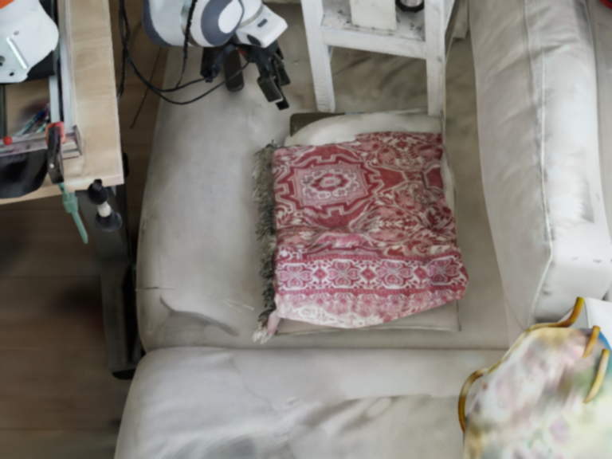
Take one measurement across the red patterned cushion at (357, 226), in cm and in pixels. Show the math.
Real span ~ 35.7 cm
Opposite edges: (262, 242), (450, 211)
Apparent span = sqrt((450 - 262)**2 + (242 - 211)**2) = 191 px
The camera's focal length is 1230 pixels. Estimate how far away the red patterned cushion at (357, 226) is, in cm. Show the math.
Depth = focal length * real span / apparent span = 1230 * 35.7 / 191 = 229.9 cm
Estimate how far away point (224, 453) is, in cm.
212.6
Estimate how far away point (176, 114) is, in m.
2.52
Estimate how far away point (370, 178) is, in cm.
232.2
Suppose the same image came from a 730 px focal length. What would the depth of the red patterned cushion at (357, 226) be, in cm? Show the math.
Depth = focal length * real span / apparent span = 730 * 35.7 / 191 = 136.4 cm
